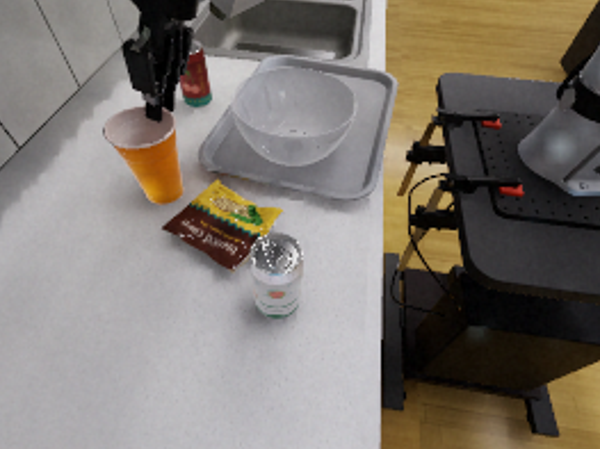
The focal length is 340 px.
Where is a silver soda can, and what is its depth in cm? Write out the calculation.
Location: (284, 281)
Endpoints: (251, 275), (302, 275)
Size in the image = 302 - 251 = 51 px
Actual size ~ 5.2 cm
Distance = focal length * actual size / size in the image = 340 * 5.2 / 51 = 34.7 cm
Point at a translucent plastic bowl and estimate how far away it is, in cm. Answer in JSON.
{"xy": [297, 119], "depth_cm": 63.2}
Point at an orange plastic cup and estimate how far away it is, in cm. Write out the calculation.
Location: (147, 140)
Endpoints: (130, 168), (175, 135)
Size in the image = sqrt((175 - 130)**2 + (168 - 135)**2) = 56 px
Actual size ~ 7.4 cm
Distance = focal length * actual size / size in the image = 340 * 7.4 / 56 = 44.9 cm
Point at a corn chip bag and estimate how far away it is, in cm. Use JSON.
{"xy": [224, 217], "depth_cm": 47.0}
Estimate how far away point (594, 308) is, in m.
0.83
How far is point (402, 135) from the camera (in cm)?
203.9
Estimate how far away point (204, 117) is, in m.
0.66
